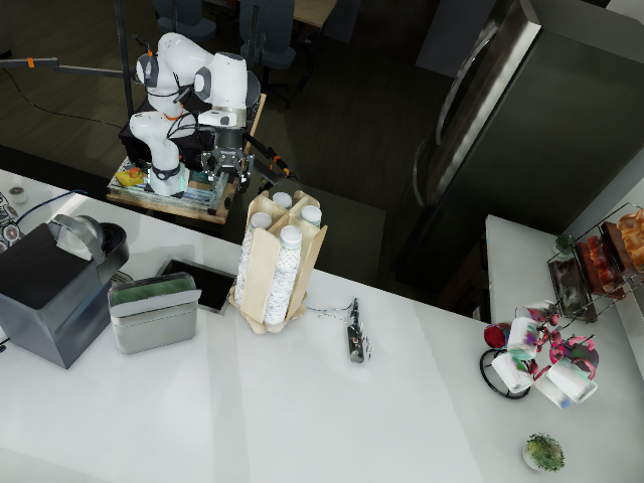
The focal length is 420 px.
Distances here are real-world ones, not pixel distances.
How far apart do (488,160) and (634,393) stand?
1.22 metres

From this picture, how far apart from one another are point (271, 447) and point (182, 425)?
10.44 inches

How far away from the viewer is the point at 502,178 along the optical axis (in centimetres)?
223.3

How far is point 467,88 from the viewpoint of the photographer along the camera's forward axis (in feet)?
7.92

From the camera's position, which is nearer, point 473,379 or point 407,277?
point 473,379

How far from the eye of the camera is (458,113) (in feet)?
7.89

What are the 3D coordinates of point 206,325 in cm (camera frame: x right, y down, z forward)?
(-39.8, 29.0, 143.8)

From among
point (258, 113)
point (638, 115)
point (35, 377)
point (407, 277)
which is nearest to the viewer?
point (35, 377)

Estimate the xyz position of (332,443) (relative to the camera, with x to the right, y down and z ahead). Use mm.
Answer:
(32, 615, 1270)

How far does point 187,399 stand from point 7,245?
72.1cm

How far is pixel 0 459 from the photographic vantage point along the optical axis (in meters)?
1.05

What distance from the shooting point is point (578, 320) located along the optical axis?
1878mm

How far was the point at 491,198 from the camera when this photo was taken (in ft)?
7.65

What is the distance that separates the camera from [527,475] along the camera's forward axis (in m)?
1.34

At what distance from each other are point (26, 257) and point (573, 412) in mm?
1861

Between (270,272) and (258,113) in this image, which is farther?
(258,113)

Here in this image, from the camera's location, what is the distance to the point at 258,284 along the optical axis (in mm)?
1325

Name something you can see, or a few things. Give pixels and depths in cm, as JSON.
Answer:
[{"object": "silver bin", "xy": [161, 314], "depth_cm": 121.3}, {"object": "gadget", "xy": [354, 314], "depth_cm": 157.0}, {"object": "mug tree", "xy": [566, 360], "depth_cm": 133.2}]
